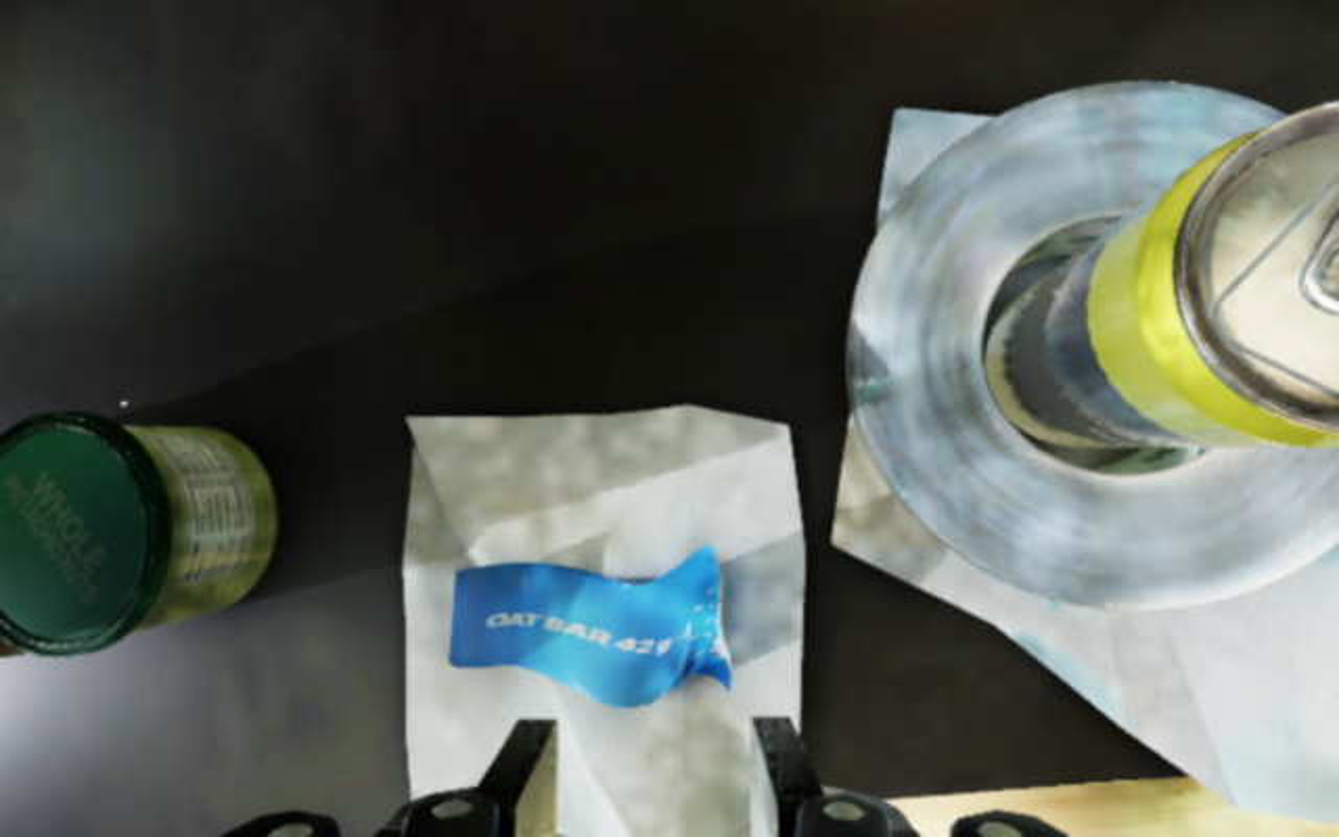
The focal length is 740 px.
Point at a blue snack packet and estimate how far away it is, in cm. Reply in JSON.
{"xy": [540, 601], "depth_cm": 28.4}
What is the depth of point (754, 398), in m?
0.283
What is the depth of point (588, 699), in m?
0.277
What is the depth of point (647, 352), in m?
0.292
